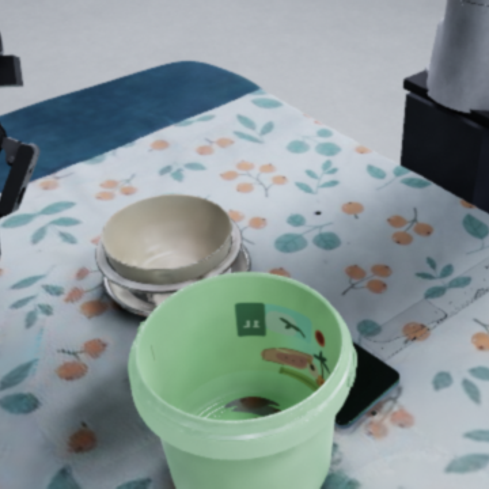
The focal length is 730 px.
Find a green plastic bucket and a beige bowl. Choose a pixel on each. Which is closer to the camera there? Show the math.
Green plastic bucket: pixel (190, 356), depth ≈ 54.4 cm
Beige bowl: pixel (177, 249), depth ≈ 71.6 cm
Compare the depths: 54.4 < 71.6
Closer: green plastic bucket
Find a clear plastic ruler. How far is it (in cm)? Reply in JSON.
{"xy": [381, 344], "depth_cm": 63.7}
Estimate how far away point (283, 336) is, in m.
0.554
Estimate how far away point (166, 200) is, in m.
0.706
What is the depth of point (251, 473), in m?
0.458
